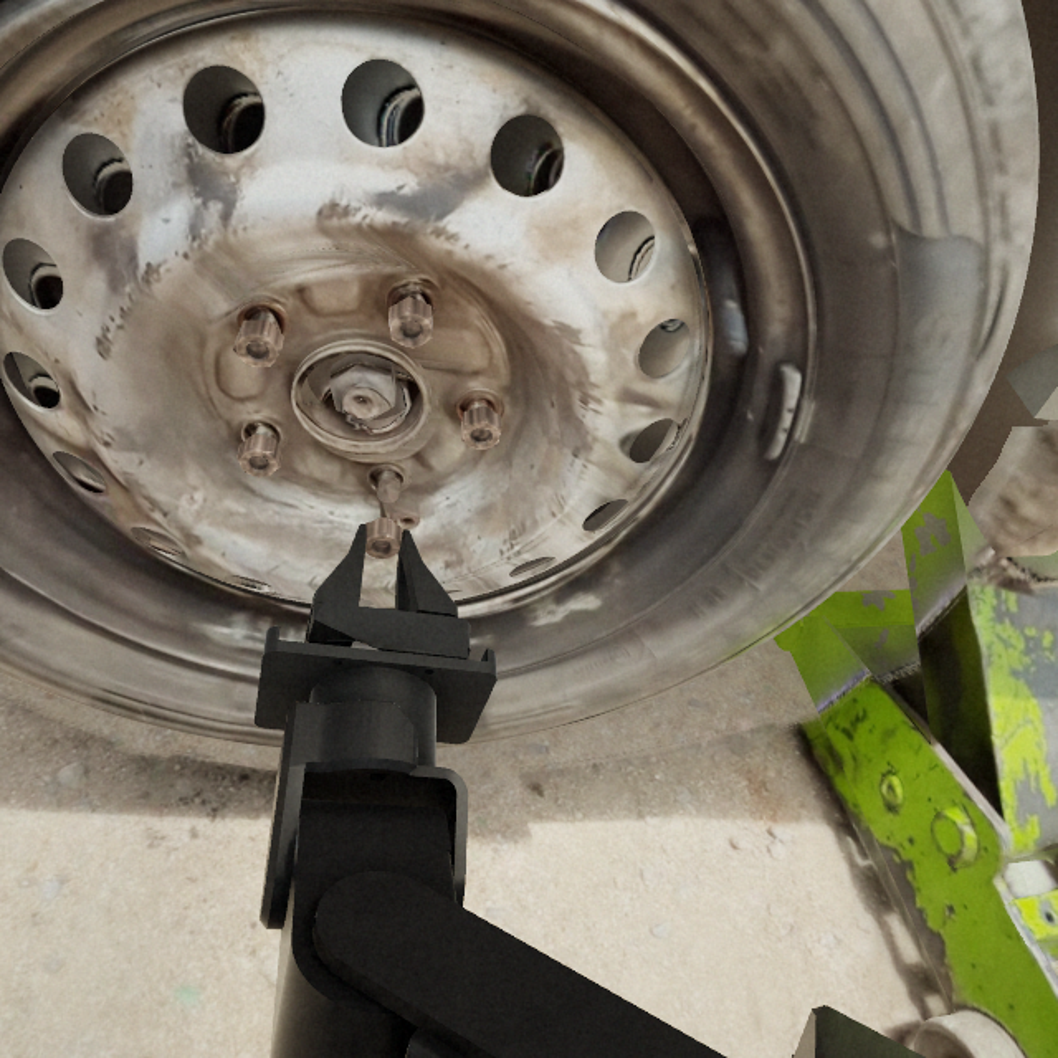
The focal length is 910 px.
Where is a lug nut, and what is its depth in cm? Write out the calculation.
Location: (381, 546)
Opposite edges: (383, 517), (383, 558)
Size in the image = 558 - 517 = 41 px
True size ≈ 2.2 cm
Depth = focal length * true size / size in the image = 910 * 2.2 / 41 = 48.8 cm
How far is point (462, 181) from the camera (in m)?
0.37
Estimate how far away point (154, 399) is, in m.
0.44
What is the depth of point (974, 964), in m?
0.69
